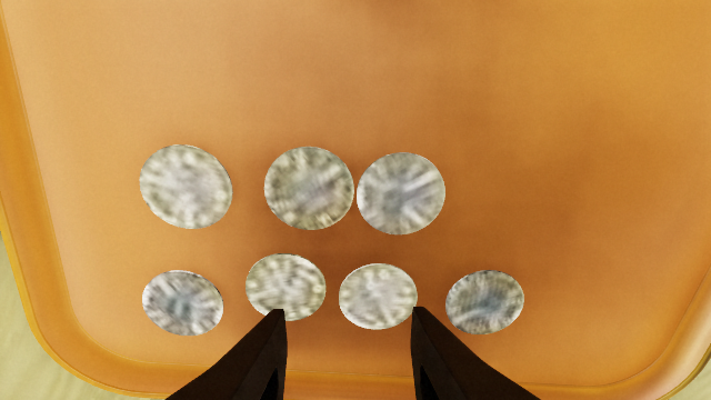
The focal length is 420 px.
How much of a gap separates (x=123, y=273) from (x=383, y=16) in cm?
10.8

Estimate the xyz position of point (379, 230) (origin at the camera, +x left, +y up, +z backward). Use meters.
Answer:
(-0.007, -0.009, -0.125)

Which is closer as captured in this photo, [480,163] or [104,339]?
[480,163]

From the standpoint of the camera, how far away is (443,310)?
140mm

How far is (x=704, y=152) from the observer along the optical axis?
11.8cm

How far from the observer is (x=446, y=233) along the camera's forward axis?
128 mm

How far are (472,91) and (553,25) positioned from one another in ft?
0.079

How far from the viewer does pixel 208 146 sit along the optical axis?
0.115m

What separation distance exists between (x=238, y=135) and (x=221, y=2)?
0.106 feet

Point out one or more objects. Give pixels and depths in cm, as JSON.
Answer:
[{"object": "silver coin", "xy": [419, 190], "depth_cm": 12.0}]

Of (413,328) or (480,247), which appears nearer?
(413,328)

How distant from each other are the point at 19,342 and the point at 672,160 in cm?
21.6

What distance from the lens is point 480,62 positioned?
0.351 ft

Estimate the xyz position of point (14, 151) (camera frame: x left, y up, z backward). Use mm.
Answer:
(89, 13, -111)

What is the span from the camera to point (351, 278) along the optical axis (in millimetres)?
132

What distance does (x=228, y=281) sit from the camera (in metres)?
0.134

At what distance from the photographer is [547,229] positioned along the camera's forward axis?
0.128 m

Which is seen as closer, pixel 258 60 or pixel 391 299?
pixel 258 60
